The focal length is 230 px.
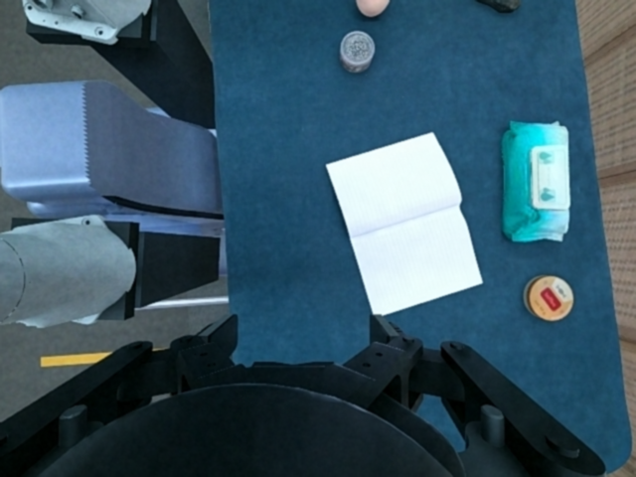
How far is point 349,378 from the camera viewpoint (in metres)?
0.062

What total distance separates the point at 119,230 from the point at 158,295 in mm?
147

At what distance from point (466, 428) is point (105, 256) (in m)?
0.476

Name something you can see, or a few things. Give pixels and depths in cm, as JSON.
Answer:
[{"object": "round tin", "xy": [554, 299], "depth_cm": 40.5}, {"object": "small round grey container", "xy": [361, 53], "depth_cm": 40.8}, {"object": "open booklet", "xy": [435, 258], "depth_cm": 41.5}]

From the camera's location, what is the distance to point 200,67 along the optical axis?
58.9 cm

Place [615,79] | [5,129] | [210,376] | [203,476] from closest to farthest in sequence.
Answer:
[203,476], [210,376], [5,129], [615,79]

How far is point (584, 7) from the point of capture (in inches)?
35.14

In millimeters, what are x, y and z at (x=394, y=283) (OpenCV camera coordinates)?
(139, 83, 414)

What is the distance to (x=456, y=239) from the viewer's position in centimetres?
41.4

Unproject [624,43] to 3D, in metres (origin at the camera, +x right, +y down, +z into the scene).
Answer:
(1.013, -0.646, 0.751)

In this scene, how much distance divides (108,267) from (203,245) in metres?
0.281

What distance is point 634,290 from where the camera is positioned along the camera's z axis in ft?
2.197

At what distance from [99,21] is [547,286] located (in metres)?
0.916

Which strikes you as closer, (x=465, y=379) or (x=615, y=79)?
(x=465, y=379)

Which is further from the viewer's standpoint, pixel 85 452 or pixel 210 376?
pixel 210 376

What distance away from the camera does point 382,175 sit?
0.411 metres

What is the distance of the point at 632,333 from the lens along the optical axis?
66.6 cm

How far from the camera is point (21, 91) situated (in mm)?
390
